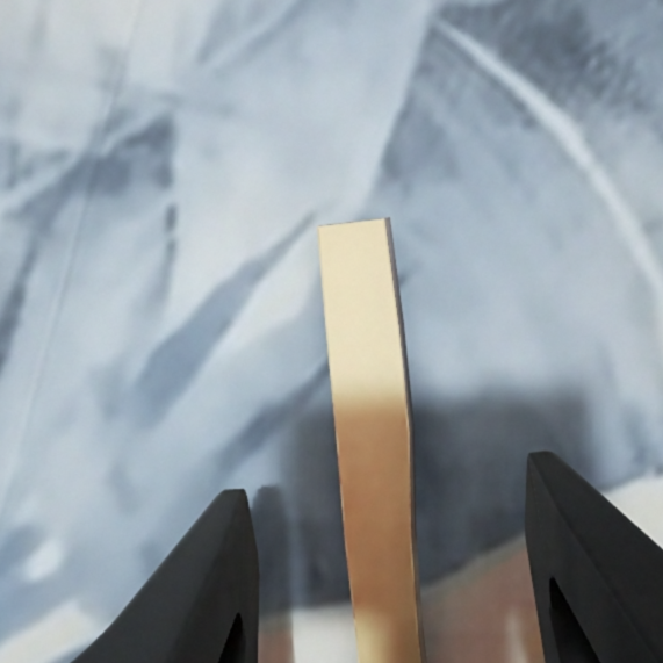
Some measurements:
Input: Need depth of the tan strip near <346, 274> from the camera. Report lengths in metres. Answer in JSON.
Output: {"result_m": 0.129}
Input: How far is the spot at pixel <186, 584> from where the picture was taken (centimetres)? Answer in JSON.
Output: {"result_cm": 8.7}
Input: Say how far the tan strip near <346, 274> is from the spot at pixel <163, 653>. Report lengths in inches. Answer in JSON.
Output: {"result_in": 2.6}
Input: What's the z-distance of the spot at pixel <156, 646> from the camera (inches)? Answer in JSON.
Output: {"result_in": 3.0}
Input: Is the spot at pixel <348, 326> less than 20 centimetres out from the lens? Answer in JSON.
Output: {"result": true}
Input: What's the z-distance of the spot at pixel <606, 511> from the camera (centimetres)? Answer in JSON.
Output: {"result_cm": 8.9}
